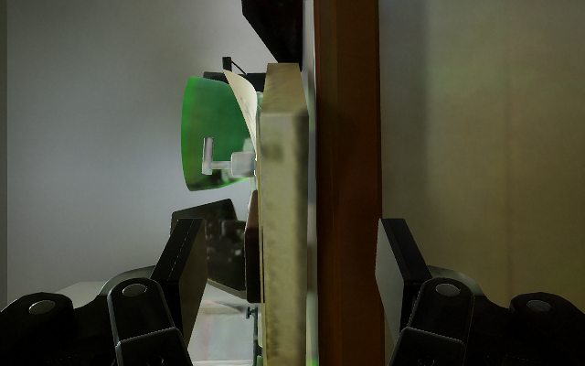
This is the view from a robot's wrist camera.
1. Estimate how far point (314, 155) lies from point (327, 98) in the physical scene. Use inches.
1.3
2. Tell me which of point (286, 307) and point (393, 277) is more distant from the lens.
point (286, 307)
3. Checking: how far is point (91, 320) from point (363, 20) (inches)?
8.6
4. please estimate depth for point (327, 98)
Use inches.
10.9
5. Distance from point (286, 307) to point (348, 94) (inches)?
4.7
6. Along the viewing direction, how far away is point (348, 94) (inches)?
10.8
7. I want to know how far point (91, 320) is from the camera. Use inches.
4.4
